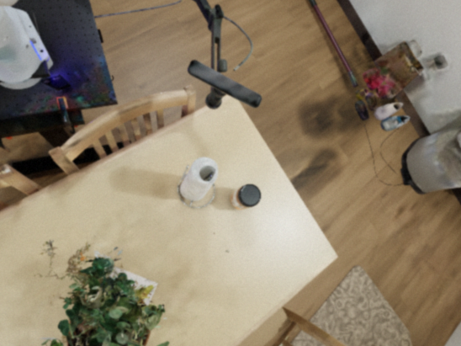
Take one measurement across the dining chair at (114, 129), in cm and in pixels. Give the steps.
Actual size ≈ 46.0 cm
Endpoints: (54, 160), (194, 89)
Size in the image = √((194 − 54)² + (160 − 89)²) = 157 px
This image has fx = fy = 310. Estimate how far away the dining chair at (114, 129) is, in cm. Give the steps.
Depth = focal length × actual size ÷ size in the image = 310 × 46.0 ÷ 157 = 90.8 cm
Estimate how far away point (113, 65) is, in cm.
179.2
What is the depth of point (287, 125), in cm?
209.4
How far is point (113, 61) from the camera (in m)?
1.795
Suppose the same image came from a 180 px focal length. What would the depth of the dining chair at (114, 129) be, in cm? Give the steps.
Depth = focal length × actual size ÷ size in the image = 180 × 46.0 ÷ 157 = 52.7 cm
